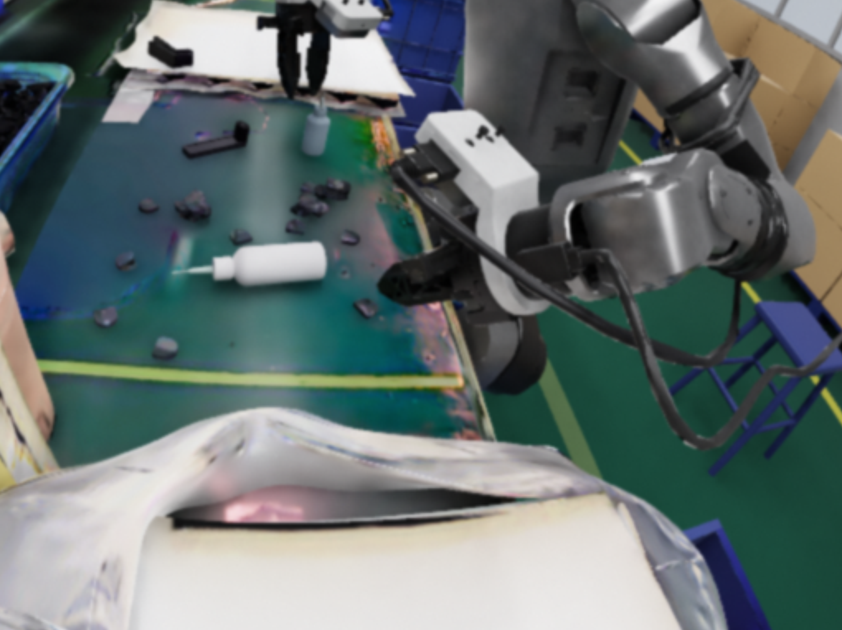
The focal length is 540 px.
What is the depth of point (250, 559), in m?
0.225
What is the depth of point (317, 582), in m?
0.228
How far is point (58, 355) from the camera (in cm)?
32.2
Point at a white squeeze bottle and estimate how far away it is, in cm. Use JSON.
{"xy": [302, 256], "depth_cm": 43.7}
